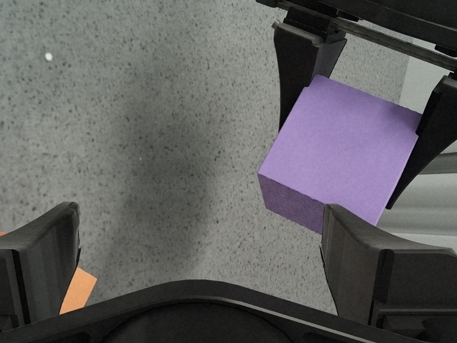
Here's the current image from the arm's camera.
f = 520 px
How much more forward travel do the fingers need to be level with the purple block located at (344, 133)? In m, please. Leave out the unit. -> 0.051
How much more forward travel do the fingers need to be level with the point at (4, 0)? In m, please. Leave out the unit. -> 0.178
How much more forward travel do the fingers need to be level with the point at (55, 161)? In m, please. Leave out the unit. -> 0.157
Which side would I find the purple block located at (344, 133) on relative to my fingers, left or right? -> right
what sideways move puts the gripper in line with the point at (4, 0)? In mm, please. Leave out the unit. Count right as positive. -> -131
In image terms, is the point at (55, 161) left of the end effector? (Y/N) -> Y.
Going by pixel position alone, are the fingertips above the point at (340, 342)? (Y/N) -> Y.
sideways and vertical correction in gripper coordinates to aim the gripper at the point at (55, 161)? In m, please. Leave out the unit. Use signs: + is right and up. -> [-0.104, -0.032]
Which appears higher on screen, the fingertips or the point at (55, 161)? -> The point at (55, 161).
